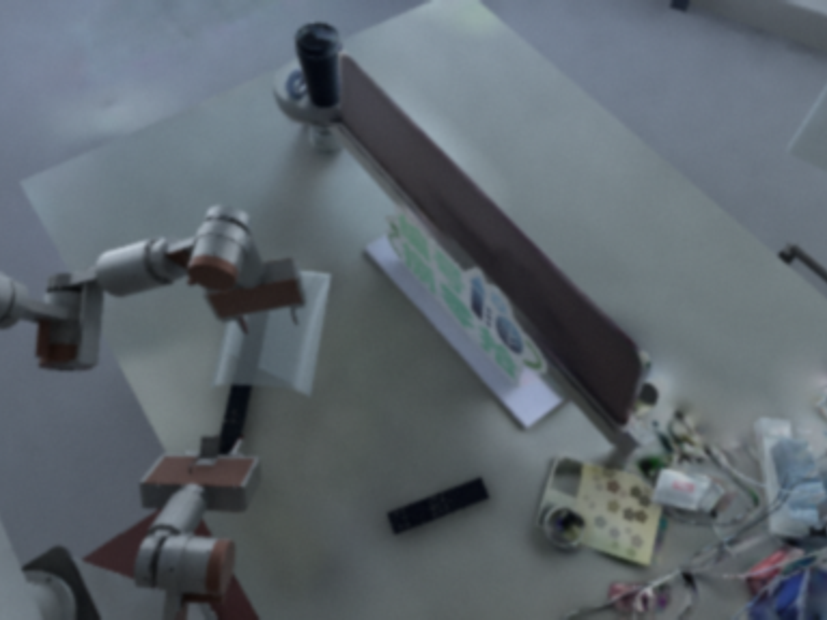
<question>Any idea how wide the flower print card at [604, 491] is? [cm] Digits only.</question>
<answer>13.8</answer>
